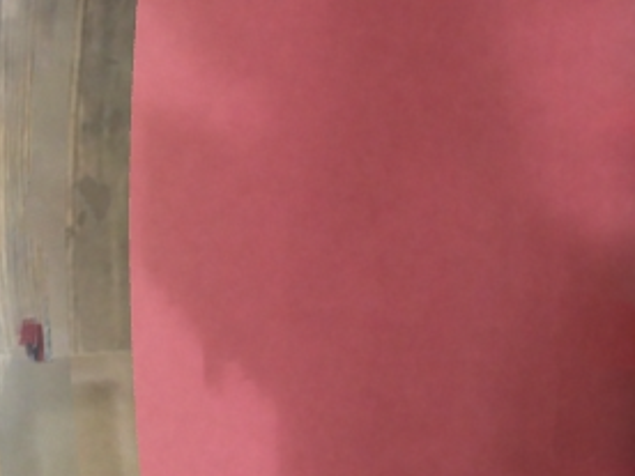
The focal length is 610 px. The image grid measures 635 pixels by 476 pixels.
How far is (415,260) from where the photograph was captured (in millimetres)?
114

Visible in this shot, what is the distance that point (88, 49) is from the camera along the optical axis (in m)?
0.84

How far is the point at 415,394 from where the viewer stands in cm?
11.4

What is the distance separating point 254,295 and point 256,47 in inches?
2.72

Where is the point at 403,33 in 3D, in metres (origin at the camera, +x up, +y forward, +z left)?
(0.040, 0.114, -0.017)

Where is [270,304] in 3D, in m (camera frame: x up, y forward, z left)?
(-0.018, 0.160, 0.012)

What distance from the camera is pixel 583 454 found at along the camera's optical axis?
0.08 metres

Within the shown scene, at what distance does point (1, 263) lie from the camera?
78.8 cm

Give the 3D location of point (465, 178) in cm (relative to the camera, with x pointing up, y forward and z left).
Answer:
(1.0, 10.2, -2.5)

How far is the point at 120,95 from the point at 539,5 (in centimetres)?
87.6

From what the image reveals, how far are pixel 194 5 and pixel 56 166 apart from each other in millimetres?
710

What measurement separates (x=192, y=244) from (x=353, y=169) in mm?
92

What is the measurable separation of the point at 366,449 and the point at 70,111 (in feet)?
2.73

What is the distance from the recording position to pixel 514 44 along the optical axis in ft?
0.30

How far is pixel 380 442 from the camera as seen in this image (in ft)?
0.40

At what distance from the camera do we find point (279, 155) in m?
0.15

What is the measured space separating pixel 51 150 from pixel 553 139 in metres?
0.85

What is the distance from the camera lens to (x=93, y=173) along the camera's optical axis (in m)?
0.86
